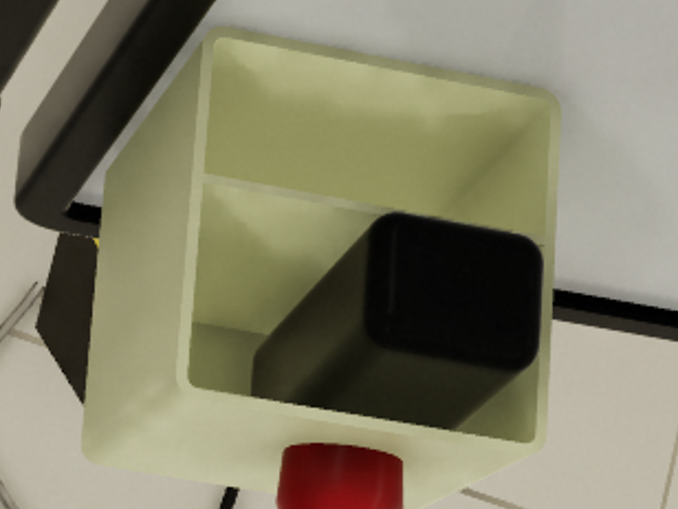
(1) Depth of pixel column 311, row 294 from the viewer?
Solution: 104.7 cm.
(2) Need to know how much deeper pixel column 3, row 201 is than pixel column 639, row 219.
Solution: About 94.0 cm further away.
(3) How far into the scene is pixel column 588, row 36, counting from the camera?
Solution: About 101.8 cm.
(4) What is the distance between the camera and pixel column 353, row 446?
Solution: 101.9 cm.
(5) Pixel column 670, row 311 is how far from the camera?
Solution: It's about 119.4 cm away.
